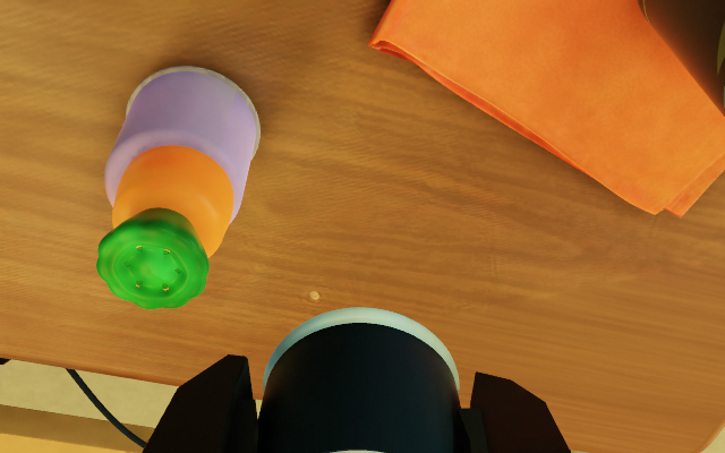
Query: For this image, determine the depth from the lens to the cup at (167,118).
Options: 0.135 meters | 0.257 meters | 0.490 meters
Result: 0.257 meters
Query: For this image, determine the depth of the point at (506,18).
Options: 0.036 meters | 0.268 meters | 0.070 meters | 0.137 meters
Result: 0.268 meters
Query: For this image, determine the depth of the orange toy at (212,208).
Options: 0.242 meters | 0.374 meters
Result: 0.242 meters
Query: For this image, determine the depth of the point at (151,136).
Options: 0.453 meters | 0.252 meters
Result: 0.252 meters
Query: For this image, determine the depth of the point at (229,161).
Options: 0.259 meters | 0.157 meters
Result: 0.259 meters
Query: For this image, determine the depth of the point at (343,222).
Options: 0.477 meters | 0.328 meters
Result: 0.328 meters
